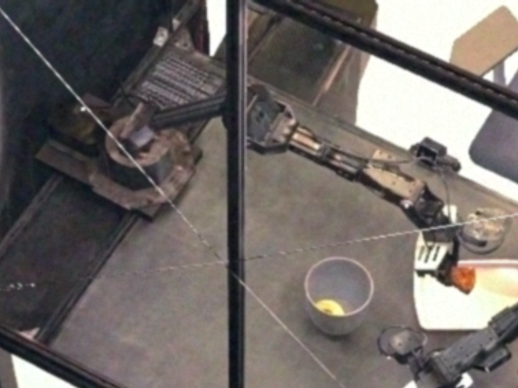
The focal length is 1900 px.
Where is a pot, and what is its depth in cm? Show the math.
Position in the image: (350, 289)
Edge pixels: (338, 257), (338, 334)
Size in pixels = 334 − 257 = 77 px
Actual size ≈ 14.0 cm
Depth = focal length × actual size / size in pixels = 1900 × 14.0 / 77 = 345.5 cm
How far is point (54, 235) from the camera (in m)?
3.629
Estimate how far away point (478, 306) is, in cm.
355.5
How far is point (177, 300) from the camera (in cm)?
355.4
